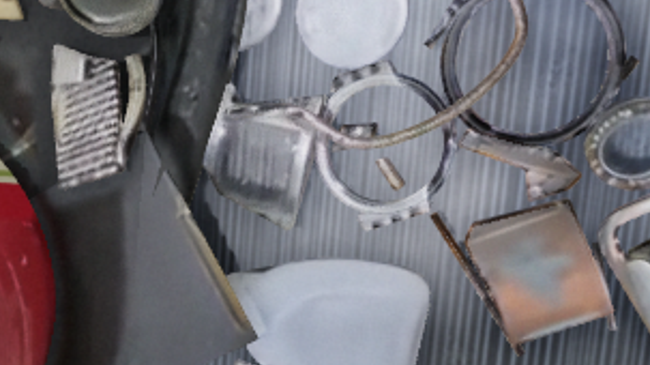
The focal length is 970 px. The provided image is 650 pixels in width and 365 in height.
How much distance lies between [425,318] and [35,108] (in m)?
0.12

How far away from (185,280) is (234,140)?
0.130ft

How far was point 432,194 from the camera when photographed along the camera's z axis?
25.2 centimetres

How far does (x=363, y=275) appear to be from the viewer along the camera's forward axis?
0.853 feet

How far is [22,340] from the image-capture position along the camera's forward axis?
23.8cm

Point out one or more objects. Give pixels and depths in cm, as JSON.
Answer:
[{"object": "rectangular watch case", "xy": [558, 290], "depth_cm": 24.6}, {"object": "round silver watch case", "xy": [636, 125], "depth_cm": 24.1}, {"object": "silver square buckle", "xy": [629, 275], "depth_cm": 24.3}]

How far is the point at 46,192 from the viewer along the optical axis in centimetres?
26.1

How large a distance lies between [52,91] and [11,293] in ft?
0.18

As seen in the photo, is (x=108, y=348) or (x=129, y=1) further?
(x=108, y=348)

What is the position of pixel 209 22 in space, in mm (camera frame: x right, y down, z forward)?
(-30, -41, 251)

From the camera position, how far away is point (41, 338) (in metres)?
0.25

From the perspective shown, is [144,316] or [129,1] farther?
[144,316]

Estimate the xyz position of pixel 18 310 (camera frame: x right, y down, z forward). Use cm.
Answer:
(-7.7, 3.2, 23.6)

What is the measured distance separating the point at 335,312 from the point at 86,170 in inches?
3.04

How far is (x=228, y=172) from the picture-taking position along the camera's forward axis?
259 mm

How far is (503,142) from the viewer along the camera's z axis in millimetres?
249

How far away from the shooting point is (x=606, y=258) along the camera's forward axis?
24.4cm
